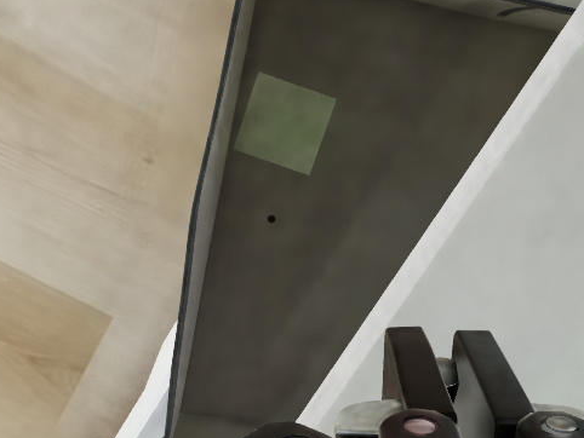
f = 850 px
What's the distance from my viewpoint to the spot at pixel column 454, row 122?
The depth at the spot at pixel column 454, row 122 is 51.1 centimetres.
From where this photo was taken, how far away is the note near column 285, row 113?
The range from the camera to the note near column 285, row 113 is 51.2 centimetres.
How far does the spot at pixel column 209, row 378 lie from the point of view of this shot?
The spot at pixel column 209, row 378 lies at roughly 55.8 centimetres from the camera.
From the camera's point of view, which is nearer: the spot at pixel column 526, row 57 or the spot at pixel column 85, row 172?
Measured from the camera, the closer of the spot at pixel column 526, row 57 and the spot at pixel column 85, row 172 is the spot at pixel column 526, row 57.
